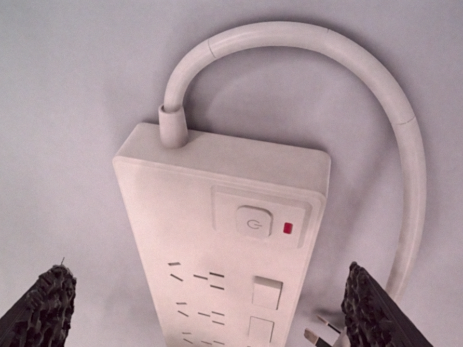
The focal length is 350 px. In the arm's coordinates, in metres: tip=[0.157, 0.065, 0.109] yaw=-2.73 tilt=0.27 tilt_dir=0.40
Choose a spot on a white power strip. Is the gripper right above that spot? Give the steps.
White power strip: pixel (244, 239)
Spot straight below the gripper: (229, 208)
Error right in the picture ≈ 0.006 m
Error up in the picture ≈ -0.021 m
Picture right, in the arm's axes = (cos(yaw), sin(yaw)) = (cos(-2.73), sin(-2.73)) = (-0.916, -0.400)
Picture up, in the arm's axes = (-sin(yaw), cos(yaw)) = (0.400, -0.916)
Move = error right × picture right + error up × picture up = 0.006 × (-0.916, -0.400) + (-0.021) × (0.400, -0.916) = (-0.014, 0.017) m
Target = tip + move = (0.157, 0.065) + (-0.014, 0.017) = (0.143, 0.082) m
Length of the move = √((-0.014)² + 0.017²) = 0.022 m
Lined up (within 0.02 m)? 0.022 ≥ 0.02, so no
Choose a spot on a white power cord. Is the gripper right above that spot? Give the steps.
White power cord: pixel (413, 236)
Spot straight below the gripper: (229, 208)
Error right in the picture ≈ 0.067 m
Error up in the picture ≈ 0.003 m
Picture right, in the arm's axes = (cos(yaw), sin(yaw)) = (cos(-2.73), sin(-2.73)) = (-0.916, -0.400)
Picture up, in the arm's axes = (-sin(yaw), cos(yaw)) = (0.400, -0.916)
Move = error right × picture right + error up × picture up = 0.067 × (-0.916, -0.400) + 0.003 × (0.400, -0.916) = (-0.060, -0.030) m
Target = tip + move = (0.157, 0.065) + (-0.060, -0.030) = (0.097, 0.035) m
Length of the move = √((-0.060)² + (-0.030)²) = 0.067 m
Lined up (within 0.02 m)? 0.067 ≥ 0.02, so no
